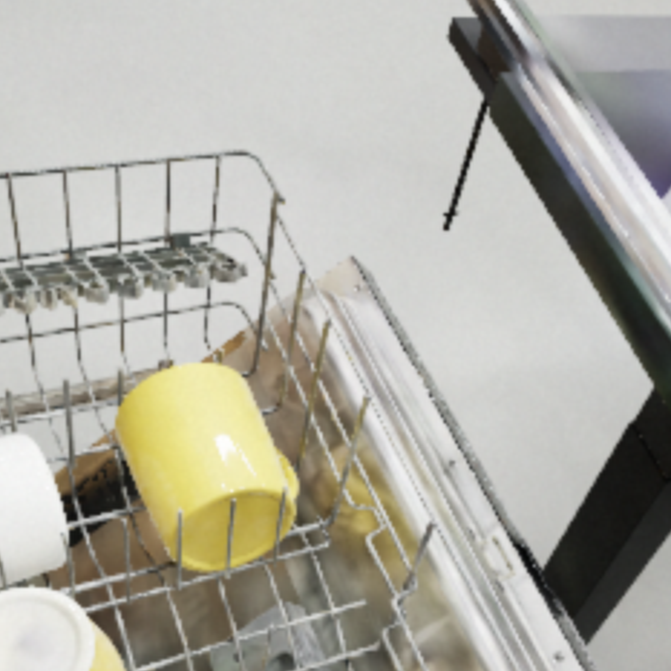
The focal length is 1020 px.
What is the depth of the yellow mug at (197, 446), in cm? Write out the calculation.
Real span ≈ 12.6 cm
Edges: (160, 371), (254, 558)
Span in pixels = √((254 − 160)² + (558 − 371)²) = 209 px
Depth = focal length × real span ÷ span in pixels = 1020 × 12.6 ÷ 209 = 61.5 cm
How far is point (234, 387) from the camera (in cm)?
62.4
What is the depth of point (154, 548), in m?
0.818
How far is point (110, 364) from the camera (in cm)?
148.6
